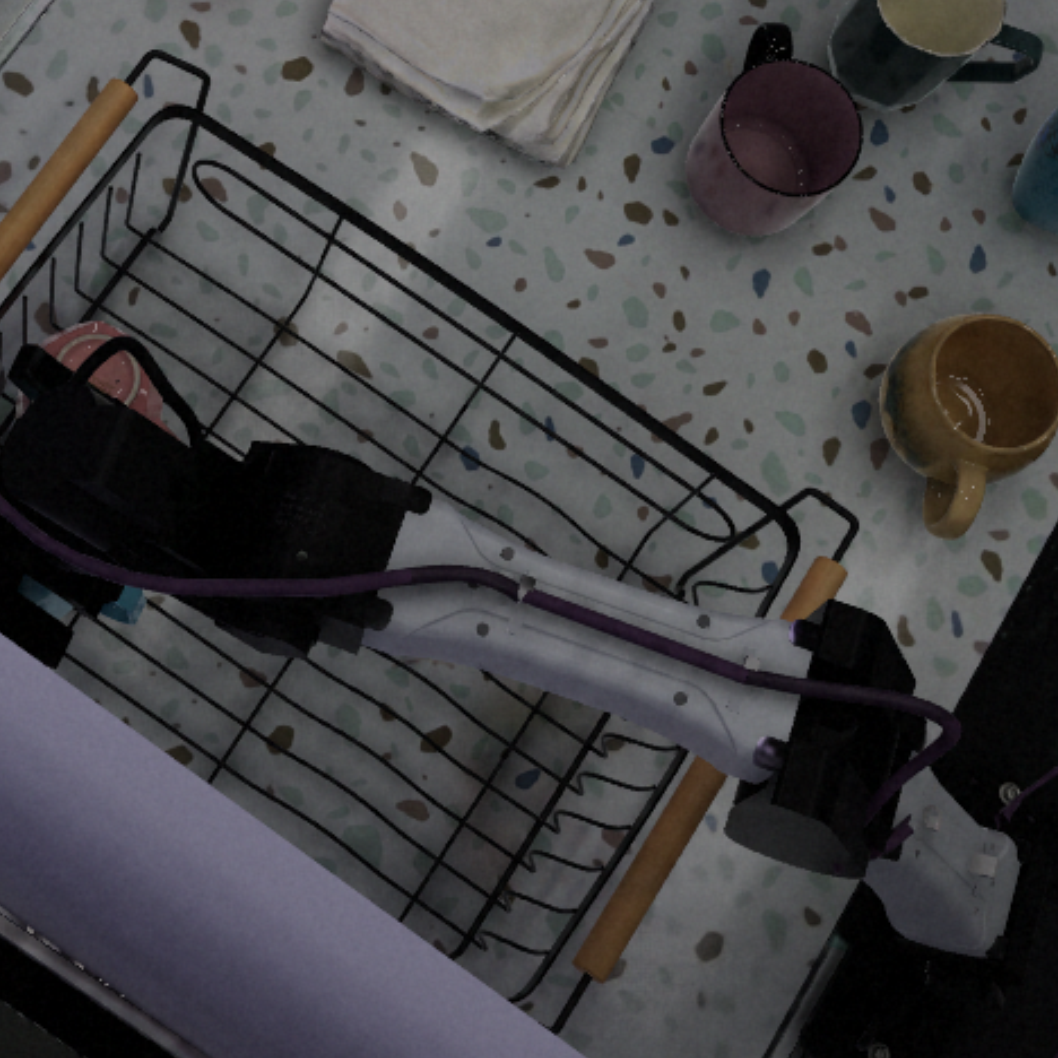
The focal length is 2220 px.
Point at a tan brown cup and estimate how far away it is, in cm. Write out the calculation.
Pixel: (982, 423)
Opposite edges: (909, 463), (1036, 332)
Apparent size = √((1036 - 909)² + (463 - 332)²) = 182 px
Real size ≈ 10.7 cm
Depth = focal length · real size / apparent size = 2220 · 10.7 / 182 = 130.5 cm
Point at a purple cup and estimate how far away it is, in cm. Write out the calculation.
Pixel: (756, 134)
Opposite edges: (730, 230), (821, 68)
Apparent size = √((821 - 730)² + (230 - 68)²) = 186 px
Real size ≈ 11.3 cm
Depth = focal length · real size / apparent size = 2220 · 11.3 / 186 = 134.9 cm
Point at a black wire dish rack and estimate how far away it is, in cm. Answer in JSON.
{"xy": [37, 197], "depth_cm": 114.4}
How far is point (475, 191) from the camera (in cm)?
139.2
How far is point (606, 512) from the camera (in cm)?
134.5
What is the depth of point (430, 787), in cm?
128.7
